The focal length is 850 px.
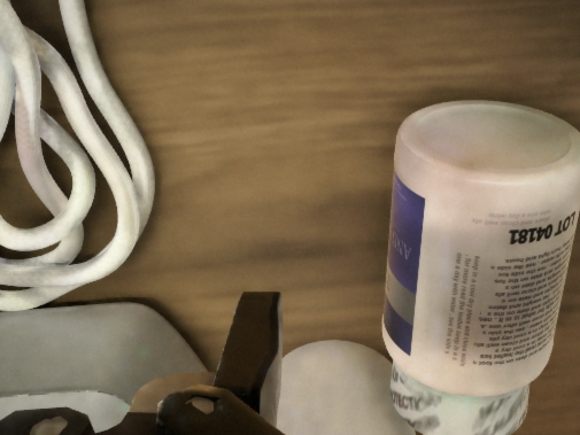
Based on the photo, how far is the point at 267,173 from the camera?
23.9cm

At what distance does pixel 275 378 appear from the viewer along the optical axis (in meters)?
0.134

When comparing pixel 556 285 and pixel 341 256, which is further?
pixel 341 256

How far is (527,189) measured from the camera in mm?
185

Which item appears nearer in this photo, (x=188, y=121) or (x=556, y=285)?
(x=556, y=285)

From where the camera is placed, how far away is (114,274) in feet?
0.853

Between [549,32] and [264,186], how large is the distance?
3.42 inches

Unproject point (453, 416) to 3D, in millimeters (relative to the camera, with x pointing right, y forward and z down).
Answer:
(43, 224, 53)

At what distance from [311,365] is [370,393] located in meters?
0.021

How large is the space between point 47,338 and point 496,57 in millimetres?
147

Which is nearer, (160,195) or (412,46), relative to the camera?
(412,46)

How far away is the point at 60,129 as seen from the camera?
9.17 inches

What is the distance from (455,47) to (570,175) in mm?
49

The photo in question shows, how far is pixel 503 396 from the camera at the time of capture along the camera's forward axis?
0.222 meters

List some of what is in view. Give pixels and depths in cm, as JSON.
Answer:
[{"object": "white bottle", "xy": [486, 191], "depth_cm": 18.5}]

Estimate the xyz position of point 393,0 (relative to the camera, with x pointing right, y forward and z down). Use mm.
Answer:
(26, 212, -54)

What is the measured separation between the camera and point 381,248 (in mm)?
249

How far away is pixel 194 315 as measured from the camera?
26.6cm
